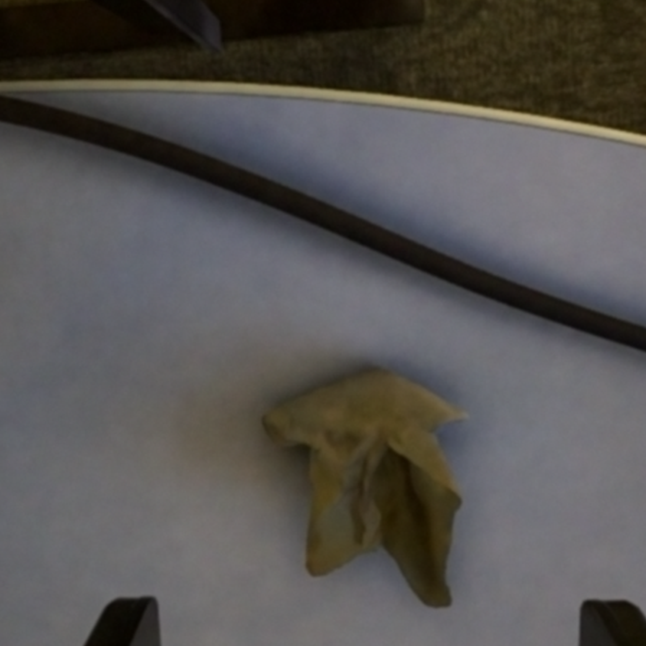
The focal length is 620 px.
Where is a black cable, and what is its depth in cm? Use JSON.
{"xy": [56, 126], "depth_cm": 13.9}
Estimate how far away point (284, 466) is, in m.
0.16
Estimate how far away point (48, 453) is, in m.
0.16
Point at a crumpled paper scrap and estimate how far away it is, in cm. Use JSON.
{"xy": [377, 476], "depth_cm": 14.4}
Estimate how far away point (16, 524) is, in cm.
16.5
